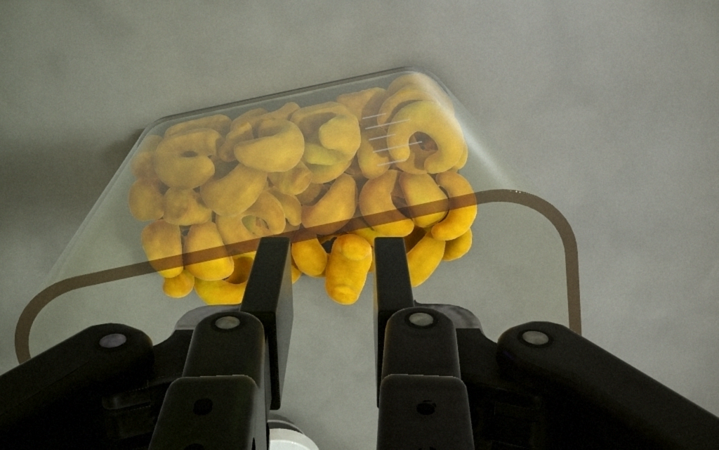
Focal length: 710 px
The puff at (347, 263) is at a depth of 32.5 cm.
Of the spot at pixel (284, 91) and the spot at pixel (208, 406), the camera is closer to the spot at pixel (208, 406).
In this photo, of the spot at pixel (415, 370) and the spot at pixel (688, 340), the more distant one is the spot at pixel (688, 340).
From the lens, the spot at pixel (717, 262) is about 38.8 cm away.
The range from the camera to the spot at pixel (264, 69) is 31.7 cm.
